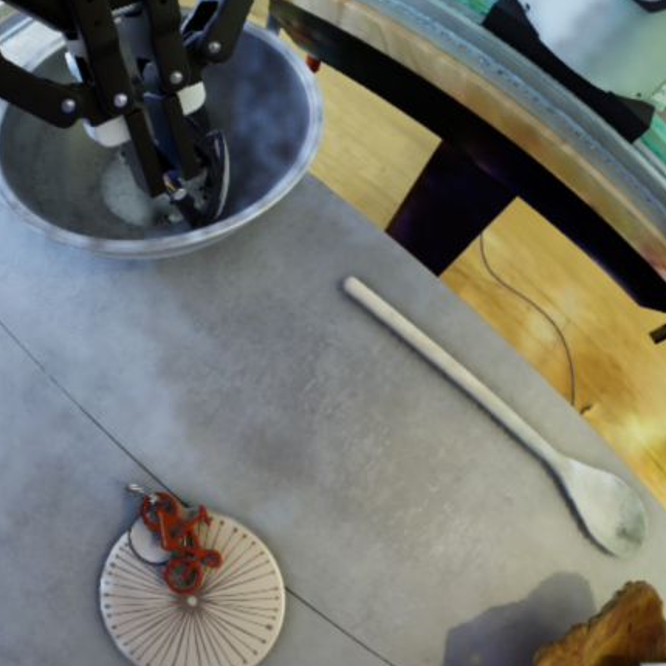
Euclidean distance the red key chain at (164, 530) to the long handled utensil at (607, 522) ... 304 mm
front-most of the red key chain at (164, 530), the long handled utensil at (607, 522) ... the red key chain
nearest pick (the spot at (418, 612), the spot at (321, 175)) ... the spot at (418, 612)
